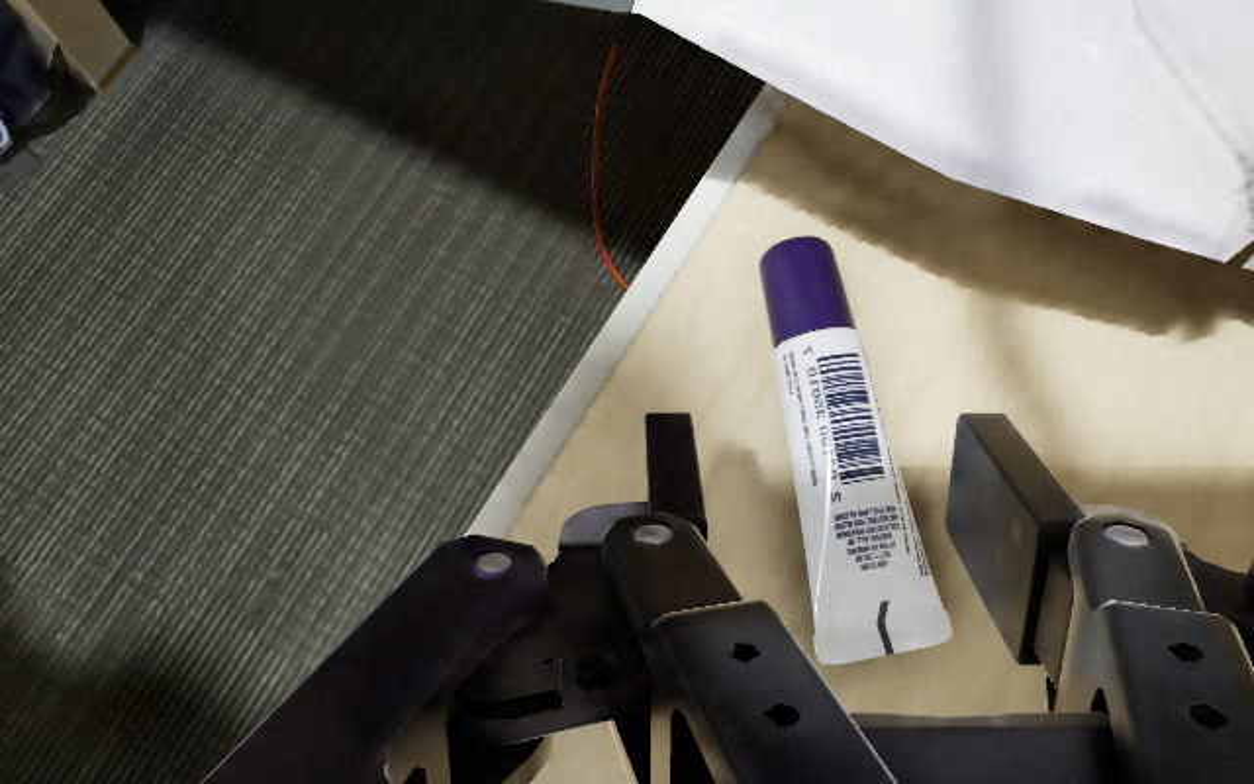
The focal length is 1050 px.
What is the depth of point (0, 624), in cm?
89.4
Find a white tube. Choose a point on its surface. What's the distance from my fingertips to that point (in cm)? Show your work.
Where the fingertips would meet: at (819, 463), depth: about 17.2 cm
White tube: at (874, 573), depth: about 19.8 cm
Forward = object depth - fingertip depth = 19.8 - 17.2 = 2.6 cm
Right of the fingertips: about 1.5 cm
Down from the fingertips: about 2.2 cm
Straight-line distance = sqrt(forward^2 + right^2 + down^2) = sqrt(2.6^2 + 1.5^2 + 2.2^2) = 3.7 cm
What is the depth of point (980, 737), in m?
0.10
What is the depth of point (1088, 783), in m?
0.09
